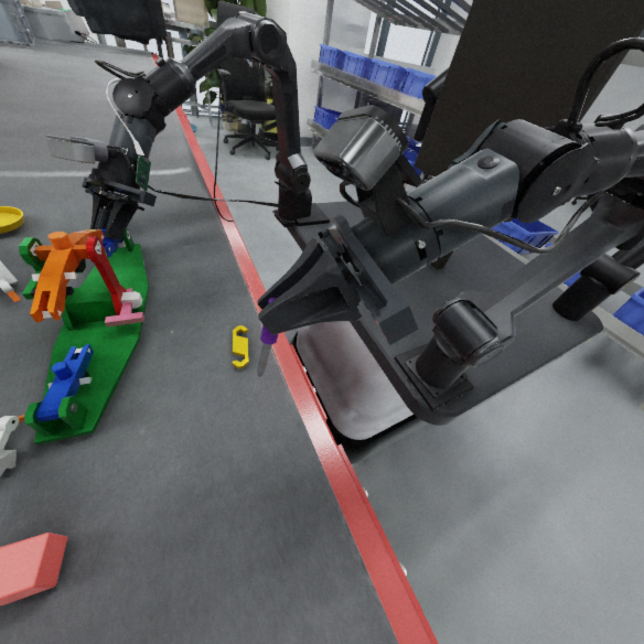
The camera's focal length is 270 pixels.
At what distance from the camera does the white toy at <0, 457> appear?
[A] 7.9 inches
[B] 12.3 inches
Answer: [B] 12.3 inches
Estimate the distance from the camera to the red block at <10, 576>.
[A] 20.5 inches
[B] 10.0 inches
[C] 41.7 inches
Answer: [B] 10.0 inches
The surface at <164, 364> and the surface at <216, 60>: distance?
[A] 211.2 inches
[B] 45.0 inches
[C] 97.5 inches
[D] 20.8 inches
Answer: [D] 20.8 inches
